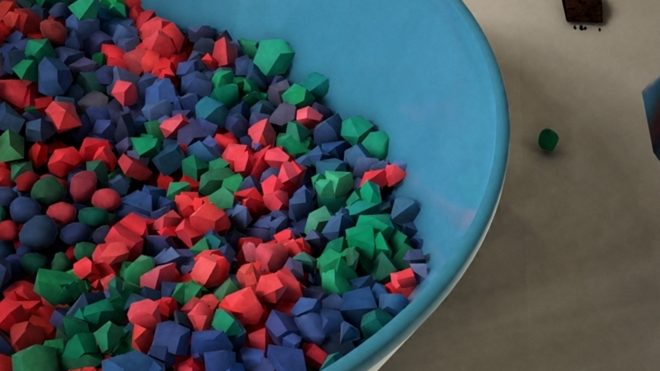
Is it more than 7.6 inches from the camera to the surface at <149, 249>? Yes.
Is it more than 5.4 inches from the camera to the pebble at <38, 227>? Yes.
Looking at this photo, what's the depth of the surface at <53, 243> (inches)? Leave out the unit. 10.8
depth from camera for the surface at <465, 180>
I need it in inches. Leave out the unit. 10.2
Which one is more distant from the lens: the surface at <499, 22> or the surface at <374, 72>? surface at <499, 22>
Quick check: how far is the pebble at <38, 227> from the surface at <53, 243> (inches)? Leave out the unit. 0.2
